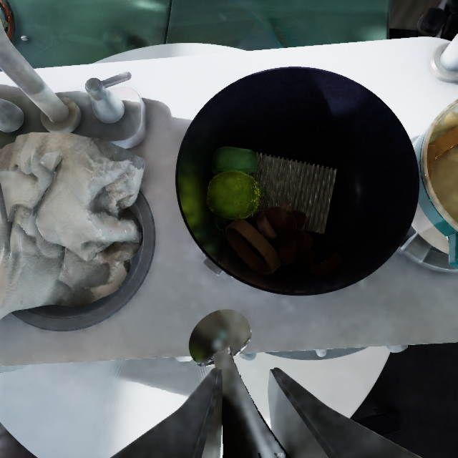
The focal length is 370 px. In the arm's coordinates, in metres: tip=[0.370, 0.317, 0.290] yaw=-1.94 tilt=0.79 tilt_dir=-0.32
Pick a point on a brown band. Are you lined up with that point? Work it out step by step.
Brown band: at (244, 255)
Going straight down, the gripper lands at: (246, 333)
Offset right in the picture ≈ -0.001 m
Offset up in the picture ≈ 0.063 m
Picture right, in the arm's axes = (cos(yaw), sin(yaw)) = (cos(-1.94), sin(-1.94)) = (-0.361, -0.933)
Picture up, in the arm's axes = (-sin(yaw), cos(yaw)) = (0.933, -0.361)
Move = offset right × picture right + offset up × picture up = -0.001 × (-0.361, -0.933) + 0.063 × (0.933, -0.361) = (0.059, -0.022) m
Target = tip + move = (0.370, 0.317) + (0.059, -0.022) = (0.429, 0.295) m
Length of the move = √(0.059² + (-0.022)²) = 0.063 m
Lined up (within 0.02 m)? 0.063 ≥ 0.02, so no
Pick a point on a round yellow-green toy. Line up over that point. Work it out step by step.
Round yellow-green toy: at (228, 187)
Going straight down, the gripper lands at: (246, 333)
Offset right in the picture ≈ -0.012 m
Offset up in the picture ≈ 0.113 m
Picture right, in the arm's axes = (cos(yaw), sin(yaw)) = (cos(-1.94), sin(-1.94)) = (-0.361, -0.933)
Picture up, in the arm's axes = (-sin(yaw), cos(yaw)) = (0.933, -0.361)
Move = offset right × picture right + offset up × picture up = -0.012 × (-0.361, -0.933) + 0.113 × (0.933, -0.361) = (0.110, -0.030) m
Target = tip + move = (0.370, 0.317) + (0.110, -0.030) = (0.480, 0.287) m
Length of the move = √(0.110² + (-0.030)²) = 0.114 m
Lined up already (within 0.02 m)? 0.114 ≥ 0.02, so no
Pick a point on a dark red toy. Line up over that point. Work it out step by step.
Dark red toy: at (291, 246)
Going straight down, the gripper lands at: (246, 333)
Offset right in the picture ≈ 0.035 m
Offset up in the picture ≈ 0.067 m
Picture right, in the arm's axes = (cos(yaw), sin(yaw)) = (cos(-1.94), sin(-1.94)) = (-0.361, -0.933)
Picture up, in the arm's axes = (-sin(yaw), cos(yaw)) = (0.933, -0.361)
Move = offset right × picture right + offset up × picture up = 0.035 × (-0.361, -0.933) + 0.067 × (0.933, -0.361) = (0.050, -0.057) m
Target = tip + move = (0.370, 0.317) + (0.050, -0.057) = (0.420, 0.260) m
Length of the move = √(0.050² + (-0.057)²) = 0.076 m
Lined up already (within 0.02 m)? 0.076 ≥ 0.02, so no
